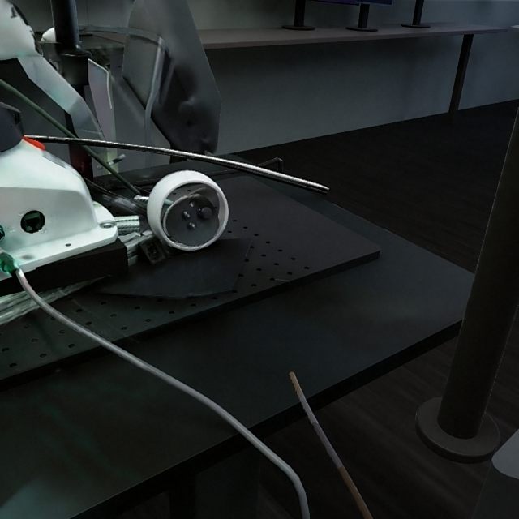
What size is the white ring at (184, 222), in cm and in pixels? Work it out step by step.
Real size ≈ 9.8 cm
Edge pixels: (158, 181), (216, 239)
Size in pixels = √((216 - 158)² + (239 - 181)²) = 82 px
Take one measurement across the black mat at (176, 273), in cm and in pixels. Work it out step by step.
Real size ≈ 16.9 cm
Edge pixels: (92, 287), (243, 263)
Size in pixels = √((243 - 92)² + (287 - 263)²) = 153 px
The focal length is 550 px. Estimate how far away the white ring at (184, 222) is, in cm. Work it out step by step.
Depth = focal length · real size / size in pixels = 550 · 9.8 / 82 = 65.7 cm
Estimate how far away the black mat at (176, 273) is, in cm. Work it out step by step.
Depth = focal length · real size / size in pixels = 550 · 16.9 / 153 = 60.8 cm
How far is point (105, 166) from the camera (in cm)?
76.1
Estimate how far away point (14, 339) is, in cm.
50.0
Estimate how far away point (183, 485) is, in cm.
53.0
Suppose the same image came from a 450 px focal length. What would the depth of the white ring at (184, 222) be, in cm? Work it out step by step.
Depth = focal length · real size / size in pixels = 450 · 9.8 / 82 = 53.8 cm
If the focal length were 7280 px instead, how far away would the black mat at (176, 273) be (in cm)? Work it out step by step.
Depth = focal length · real size / size in pixels = 7280 · 16.9 / 153 = 804.1 cm
